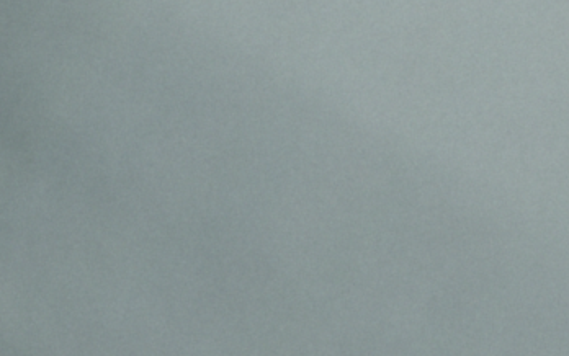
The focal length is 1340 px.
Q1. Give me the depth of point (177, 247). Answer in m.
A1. 0.19

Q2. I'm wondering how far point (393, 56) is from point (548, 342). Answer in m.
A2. 0.04

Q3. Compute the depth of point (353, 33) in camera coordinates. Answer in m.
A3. 0.17

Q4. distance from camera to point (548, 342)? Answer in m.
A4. 0.16

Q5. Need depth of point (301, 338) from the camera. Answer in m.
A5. 0.18

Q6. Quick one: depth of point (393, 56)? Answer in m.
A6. 0.17

